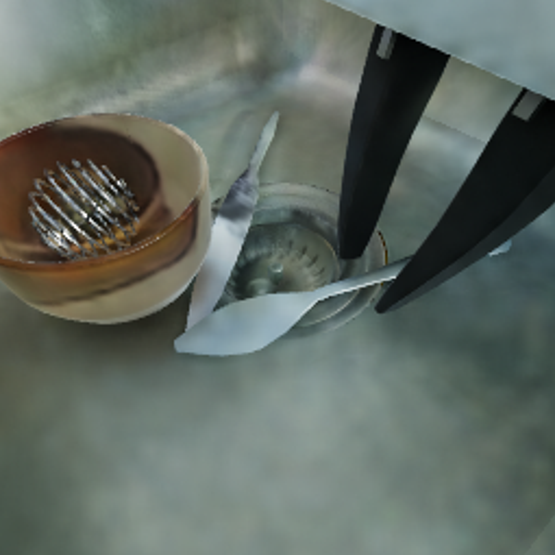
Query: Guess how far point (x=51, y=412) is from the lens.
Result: 4.9 inches.
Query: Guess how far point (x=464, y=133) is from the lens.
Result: 9.9 inches.
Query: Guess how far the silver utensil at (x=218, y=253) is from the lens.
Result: 7.8 inches.
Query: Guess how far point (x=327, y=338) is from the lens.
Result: 6.7 inches.
